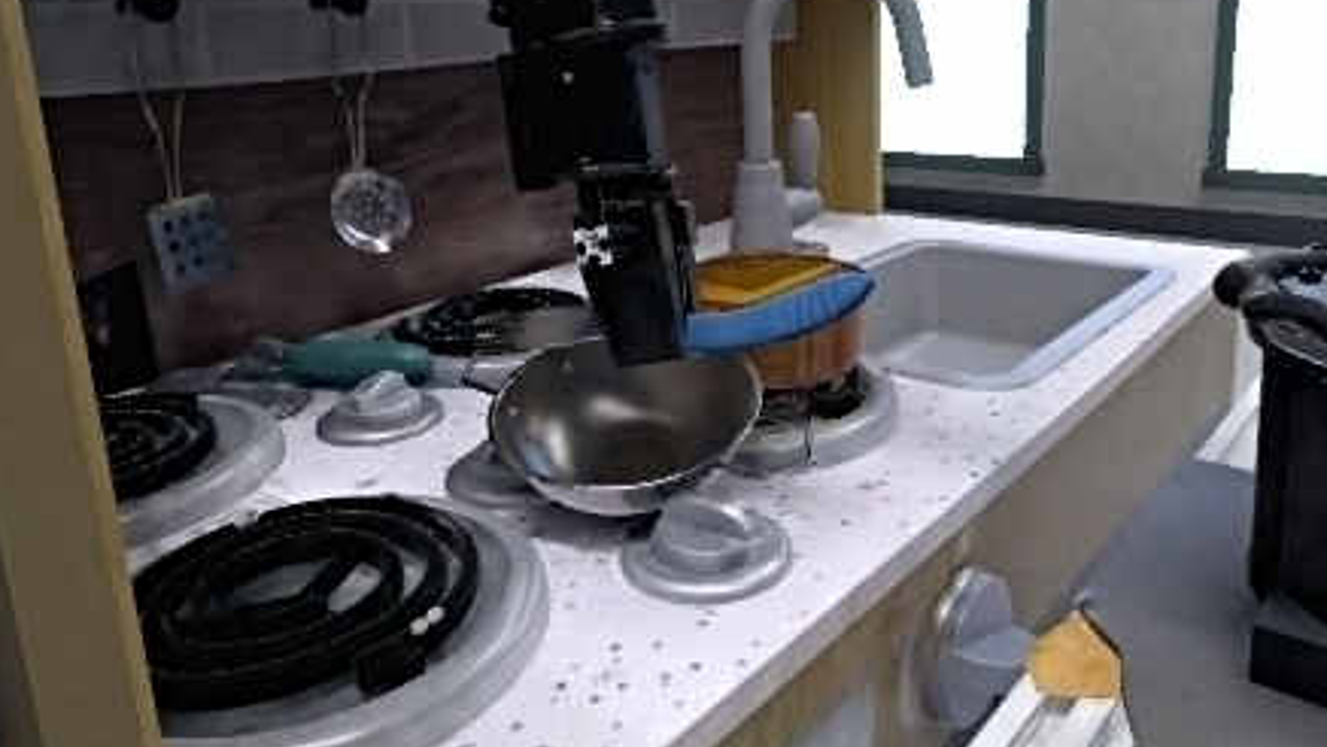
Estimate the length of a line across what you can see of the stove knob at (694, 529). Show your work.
Physical size ~ 3.6 cm
Opposite edges: (652, 529), (767, 529)
Size in the image = 767 - 652 = 115 px
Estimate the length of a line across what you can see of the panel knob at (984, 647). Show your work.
Physical size ~ 5.5 cm
Opposite edges: (947, 722), (1010, 595)
Size in the image = sqrt((1010 - 947)**2 + (722 - 595)**2) = 142 px
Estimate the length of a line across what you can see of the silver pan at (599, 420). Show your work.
Physical size ~ 11.3 cm
Opposite edges: (486, 426), (813, 426)
Size in the image = 813 - 486 = 327 px
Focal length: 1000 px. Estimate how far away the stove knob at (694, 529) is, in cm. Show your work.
Depth = focal length * physical size / size in the image = 1000 * 3.6 / 115 = 31.3 cm
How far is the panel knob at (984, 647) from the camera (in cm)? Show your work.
Depth = focal length * physical size / size in the image = 1000 * 5.5 / 142 = 38.7 cm
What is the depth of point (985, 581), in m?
0.36
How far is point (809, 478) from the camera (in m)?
0.37
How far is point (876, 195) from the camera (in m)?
0.83
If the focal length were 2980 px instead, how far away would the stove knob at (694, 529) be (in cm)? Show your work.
Depth = focal length * physical size / size in the image = 2980 * 3.6 / 115 = 93.3 cm
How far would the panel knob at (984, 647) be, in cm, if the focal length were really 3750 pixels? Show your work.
Depth = focal length * physical size / size in the image = 3750 * 5.5 / 142 = 145.2 cm
